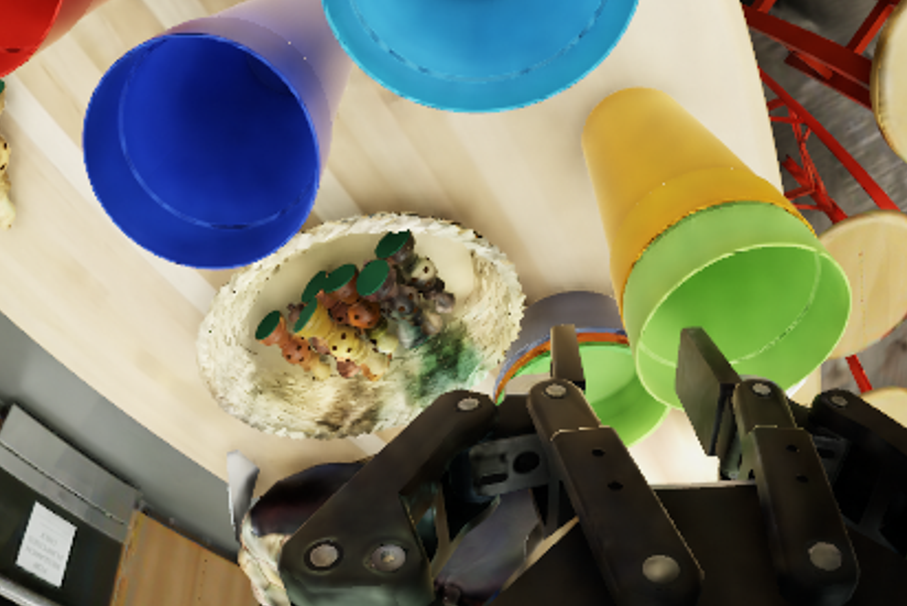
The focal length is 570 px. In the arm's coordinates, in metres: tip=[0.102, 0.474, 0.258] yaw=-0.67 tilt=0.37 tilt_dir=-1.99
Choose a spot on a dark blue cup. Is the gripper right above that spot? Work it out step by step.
Dark blue cup: pixel (181, 111)
Going straight down, the gripper lands at: (546, 106)
Error right in the image ≈ -0.170 m
Error up in the image ≈ 0.049 m
Image right, in the arm's axes = (cos(yaw), sin(yaw)) = (cos(-0.67), sin(-0.67)) = (0.784, -0.621)
Image up, in the arm's axes = (-sin(yaw), cos(yaw)) = (0.621, 0.784)
Move = error right × image right + error up × image up = -0.170 × (0.784, -0.621) + 0.049 × (0.621, 0.784) = (-0.103, 0.144) m
Goal = tip + move = (0.102, 0.474) + (-0.103, 0.144) = (-0.001, 0.618) m
Length of the move = √((-0.103)² + 0.144²) = 0.177 m
Lined up (within 0.02 m)? 0.177 ≥ 0.02, so no
